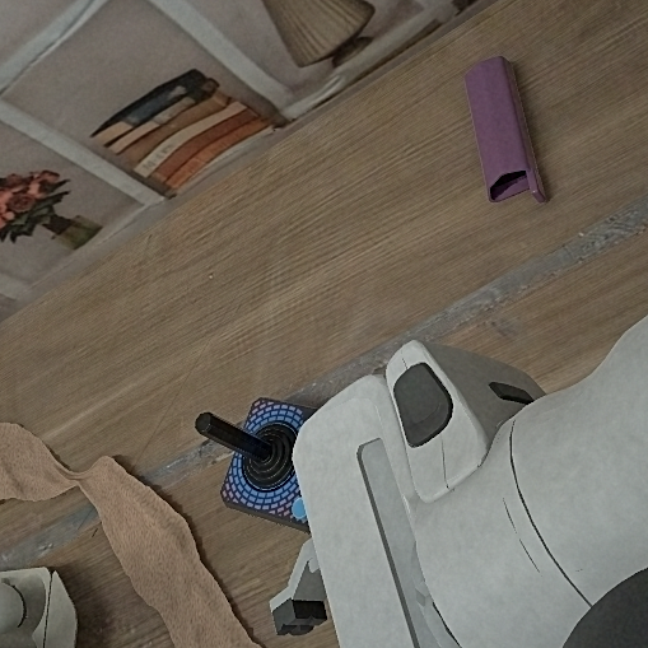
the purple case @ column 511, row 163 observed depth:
25.6 in
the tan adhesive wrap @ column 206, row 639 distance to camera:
26.0 in
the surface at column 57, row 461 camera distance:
32.4 in
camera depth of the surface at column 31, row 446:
33.6 in
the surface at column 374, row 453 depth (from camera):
14.5 in
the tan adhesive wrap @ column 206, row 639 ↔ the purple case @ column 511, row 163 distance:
15.6 in
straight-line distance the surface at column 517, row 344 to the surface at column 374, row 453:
11.0 in
